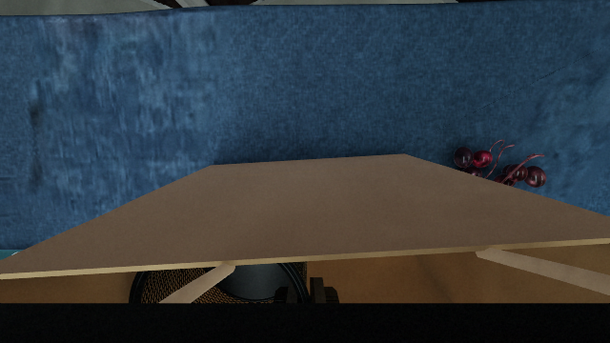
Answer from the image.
Estimate the true distance between the dark red grapes located at 509,174 and the point at 202,107. (in inches) Format: JSON
Answer: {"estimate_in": 12.2}
need distance the point at 299,266 to the point at 343,74
(in inches) Format: JSON
Answer: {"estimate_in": 8.9}
Which is further off, the point at 157,242 or the dark red grapes located at 509,174? Format: JSON
Answer: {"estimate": "dark red grapes located at 509,174"}
Roughly how much farther back than the point at 57,269 is the point at 343,74, in inches? Format: JSON
Answer: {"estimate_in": 9.7}
Say which is more distant from the camera: the point at 168,320 or the point at 299,266. Format: JSON
Answer: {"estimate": "point at 299,266"}
Tell me the distance between the camera and the point at 403,240. (in inches) Format: JSON
Answer: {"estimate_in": 4.0}
Find the real distance, not the image one, between the point at 157,242 and the point at 403,240. (in inches) Format: JSON
Answer: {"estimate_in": 3.2}
How far away from the viewer does the point at 202,107 sit, in inches? Format: JSON
Answer: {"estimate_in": 13.7}
